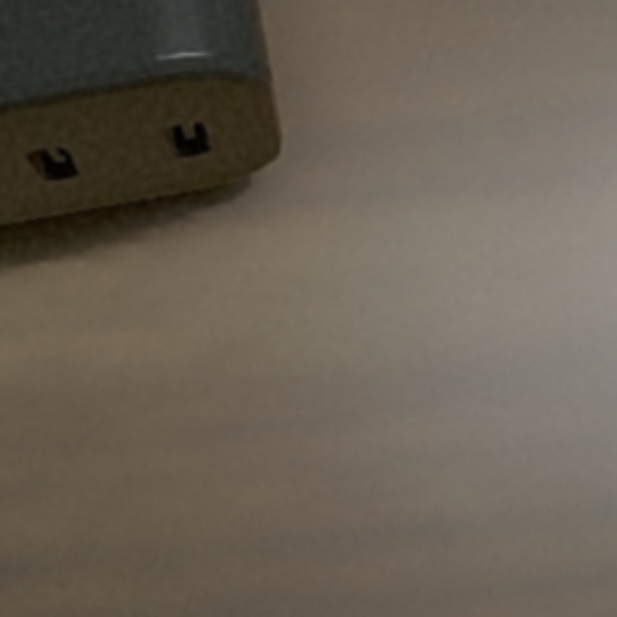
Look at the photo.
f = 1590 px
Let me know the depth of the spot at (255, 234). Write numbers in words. one hundred thirty-nine millimetres
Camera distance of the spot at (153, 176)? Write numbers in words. one hundred thirty-two millimetres
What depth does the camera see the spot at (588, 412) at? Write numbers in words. one hundred thirty-five millimetres
